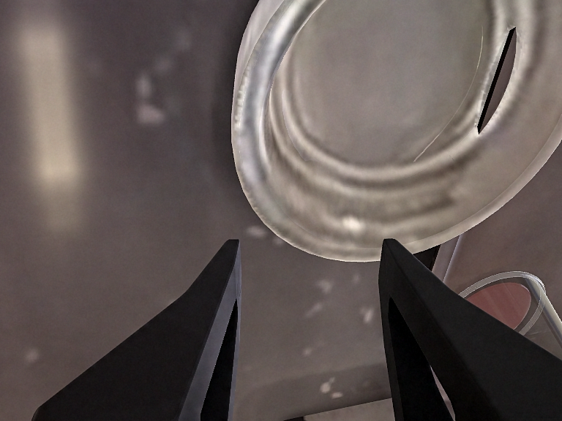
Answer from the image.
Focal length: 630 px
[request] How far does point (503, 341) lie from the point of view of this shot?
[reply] Around 9.9 centimeters.
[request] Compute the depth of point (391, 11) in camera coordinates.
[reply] That's 17.4 centimeters.
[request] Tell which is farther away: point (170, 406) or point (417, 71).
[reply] My answer is point (417, 71).
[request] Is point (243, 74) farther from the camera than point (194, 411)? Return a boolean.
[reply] True
